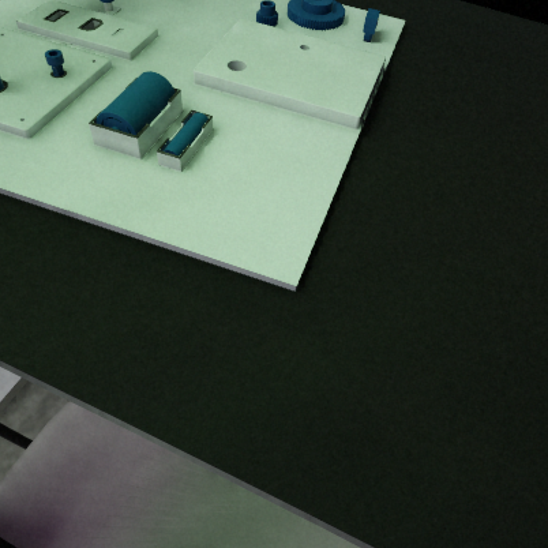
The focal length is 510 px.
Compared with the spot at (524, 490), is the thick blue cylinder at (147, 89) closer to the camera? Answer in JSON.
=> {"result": false}
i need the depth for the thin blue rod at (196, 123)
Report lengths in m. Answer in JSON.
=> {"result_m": 0.379}
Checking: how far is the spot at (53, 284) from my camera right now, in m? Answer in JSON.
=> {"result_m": 0.314}
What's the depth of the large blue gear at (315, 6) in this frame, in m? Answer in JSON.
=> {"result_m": 0.493}
